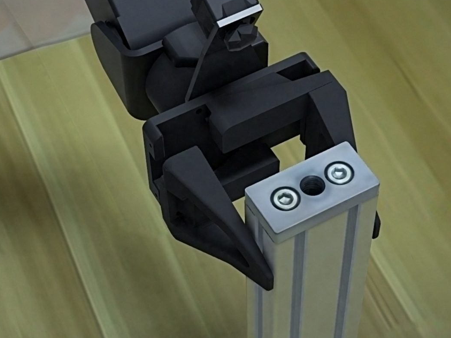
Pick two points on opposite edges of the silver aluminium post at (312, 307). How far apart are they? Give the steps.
Actual size ≈ 6.7 cm
Opposite edges: (246, 307), (361, 307)
Size in the image = 361 - 246 = 115 px
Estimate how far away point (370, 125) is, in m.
0.947
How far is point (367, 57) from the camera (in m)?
0.991
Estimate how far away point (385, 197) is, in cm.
90.4
